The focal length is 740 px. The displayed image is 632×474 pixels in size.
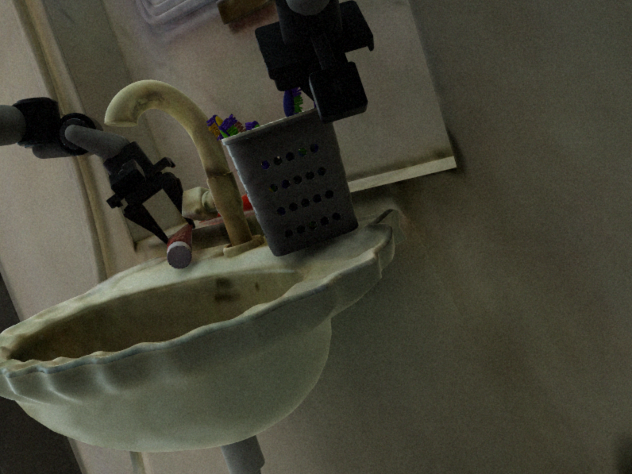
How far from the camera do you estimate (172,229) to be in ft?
3.805

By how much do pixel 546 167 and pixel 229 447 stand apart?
0.463 meters

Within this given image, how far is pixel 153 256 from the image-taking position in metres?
1.112

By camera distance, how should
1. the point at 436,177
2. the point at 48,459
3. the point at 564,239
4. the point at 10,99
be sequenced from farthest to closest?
the point at 48,459 → the point at 10,99 → the point at 436,177 → the point at 564,239

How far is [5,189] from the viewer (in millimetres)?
1307

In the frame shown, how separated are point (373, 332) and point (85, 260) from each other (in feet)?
1.868

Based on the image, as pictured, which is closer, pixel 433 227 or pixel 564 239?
pixel 564 239

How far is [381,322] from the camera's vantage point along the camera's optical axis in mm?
887

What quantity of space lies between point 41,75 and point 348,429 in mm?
684

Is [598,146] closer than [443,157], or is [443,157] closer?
[598,146]

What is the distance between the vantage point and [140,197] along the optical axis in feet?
3.284

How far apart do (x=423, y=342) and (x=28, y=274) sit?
0.831 meters

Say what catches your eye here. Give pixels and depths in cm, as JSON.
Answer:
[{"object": "cream tap", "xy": [185, 113], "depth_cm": 86.0}, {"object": "grey toothbrush holder", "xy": [247, 161], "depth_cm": 73.3}, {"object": "wash basin", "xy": [246, 283], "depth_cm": 85.3}]

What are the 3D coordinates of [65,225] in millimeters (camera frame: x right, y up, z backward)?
(-423, 19, -1229)

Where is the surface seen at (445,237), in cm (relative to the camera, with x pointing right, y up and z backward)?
(14.0, -0.1, -79.6)

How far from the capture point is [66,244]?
49.04 inches

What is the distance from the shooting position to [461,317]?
816 mm

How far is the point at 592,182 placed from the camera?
2.248ft
